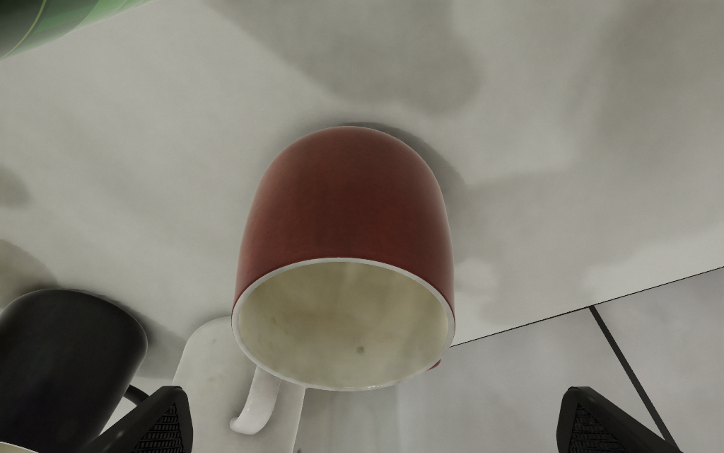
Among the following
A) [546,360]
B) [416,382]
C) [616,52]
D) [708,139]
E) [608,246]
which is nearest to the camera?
[616,52]

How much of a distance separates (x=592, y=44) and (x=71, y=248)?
0.295 meters

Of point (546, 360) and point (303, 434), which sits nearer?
point (546, 360)

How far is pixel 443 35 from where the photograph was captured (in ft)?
0.500

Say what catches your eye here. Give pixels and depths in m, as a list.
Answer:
- red cup [306, 261]: 0.108 m

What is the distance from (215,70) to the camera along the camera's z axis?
16.2cm

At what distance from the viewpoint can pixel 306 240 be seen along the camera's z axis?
11.3cm

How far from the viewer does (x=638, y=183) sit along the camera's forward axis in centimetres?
19.7

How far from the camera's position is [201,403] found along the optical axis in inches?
8.61

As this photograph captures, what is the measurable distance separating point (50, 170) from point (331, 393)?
25.2 centimetres

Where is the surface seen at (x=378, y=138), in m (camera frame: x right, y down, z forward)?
(0.007, -0.036, 0.154)

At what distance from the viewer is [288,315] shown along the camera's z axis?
0.176 metres

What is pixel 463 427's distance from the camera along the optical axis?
0.248m

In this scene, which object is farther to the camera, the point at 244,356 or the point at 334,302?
the point at 244,356

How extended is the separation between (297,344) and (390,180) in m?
0.085

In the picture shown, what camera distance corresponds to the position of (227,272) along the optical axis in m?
0.241

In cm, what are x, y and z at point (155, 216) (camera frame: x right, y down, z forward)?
(-11.7, -0.6, 21.2)

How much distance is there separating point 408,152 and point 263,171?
79 mm
